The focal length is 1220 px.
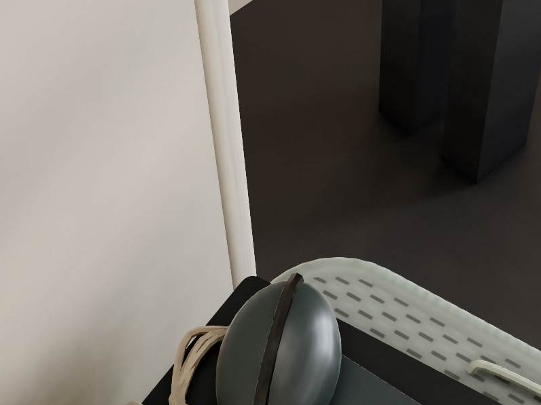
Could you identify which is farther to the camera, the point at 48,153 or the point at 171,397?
the point at 171,397

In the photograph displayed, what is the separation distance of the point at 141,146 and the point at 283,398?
0.486 ft

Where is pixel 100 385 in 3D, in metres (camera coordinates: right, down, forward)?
(-0.101, 0.109, 0.723)

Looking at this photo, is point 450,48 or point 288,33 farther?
point 288,33

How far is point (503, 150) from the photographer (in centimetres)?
128.7

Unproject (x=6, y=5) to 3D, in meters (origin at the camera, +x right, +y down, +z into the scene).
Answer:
(-0.106, -0.079, 0.487)

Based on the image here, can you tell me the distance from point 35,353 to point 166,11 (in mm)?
193

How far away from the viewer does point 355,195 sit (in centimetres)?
129.1

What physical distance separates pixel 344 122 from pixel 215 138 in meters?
0.67

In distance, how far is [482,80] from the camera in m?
1.17

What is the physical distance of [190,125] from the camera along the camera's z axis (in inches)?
26.21

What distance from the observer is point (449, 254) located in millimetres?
1242

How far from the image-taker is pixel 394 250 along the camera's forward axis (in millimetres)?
1248

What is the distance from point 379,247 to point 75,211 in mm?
679

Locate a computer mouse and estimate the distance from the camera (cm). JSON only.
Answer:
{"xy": [286, 330], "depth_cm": 62.1}

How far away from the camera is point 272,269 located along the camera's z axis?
1241 mm

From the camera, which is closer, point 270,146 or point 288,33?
point 270,146

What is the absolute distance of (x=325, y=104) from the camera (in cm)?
136.7
